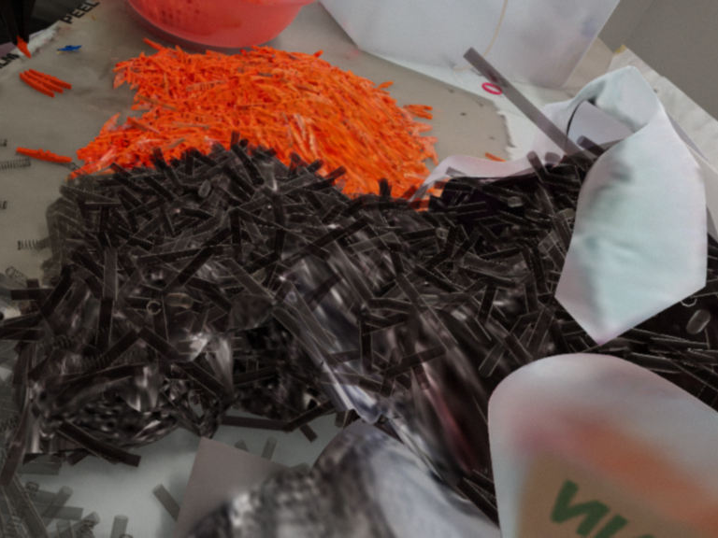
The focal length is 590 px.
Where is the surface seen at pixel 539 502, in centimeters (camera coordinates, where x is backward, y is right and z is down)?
(-27.2, 8.1, 10.6)

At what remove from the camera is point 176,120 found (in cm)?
64.1

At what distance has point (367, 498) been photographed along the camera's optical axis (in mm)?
339

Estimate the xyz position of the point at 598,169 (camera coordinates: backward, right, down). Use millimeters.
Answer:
(-304, 119, -50)

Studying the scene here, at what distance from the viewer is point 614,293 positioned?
0.241m

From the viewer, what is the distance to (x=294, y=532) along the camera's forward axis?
0.324 m

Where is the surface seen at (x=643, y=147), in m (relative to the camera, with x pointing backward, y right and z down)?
(-0.304, 0.141, -0.061)

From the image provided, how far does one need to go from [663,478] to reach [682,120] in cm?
97.4

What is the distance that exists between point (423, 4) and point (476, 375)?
845 millimetres

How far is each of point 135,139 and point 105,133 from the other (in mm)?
35

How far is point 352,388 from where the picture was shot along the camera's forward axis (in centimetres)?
37.7

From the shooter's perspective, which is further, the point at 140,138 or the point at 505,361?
the point at 140,138

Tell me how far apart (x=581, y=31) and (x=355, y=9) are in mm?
469

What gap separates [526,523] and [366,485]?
0.335ft

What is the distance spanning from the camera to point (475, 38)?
1.121 metres

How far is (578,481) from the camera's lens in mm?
271

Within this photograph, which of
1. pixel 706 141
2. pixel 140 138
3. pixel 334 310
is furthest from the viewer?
pixel 706 141

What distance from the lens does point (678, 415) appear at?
10.13 inches

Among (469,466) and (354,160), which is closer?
(469,466)

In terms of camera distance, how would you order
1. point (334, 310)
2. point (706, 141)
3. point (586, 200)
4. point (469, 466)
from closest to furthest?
point (586, 200), point (469, 466), point (334, 310), point (706, 141)

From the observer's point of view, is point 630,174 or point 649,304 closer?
point 649,304

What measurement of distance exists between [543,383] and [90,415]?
24.6 centimetres

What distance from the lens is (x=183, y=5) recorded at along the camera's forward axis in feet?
2.445
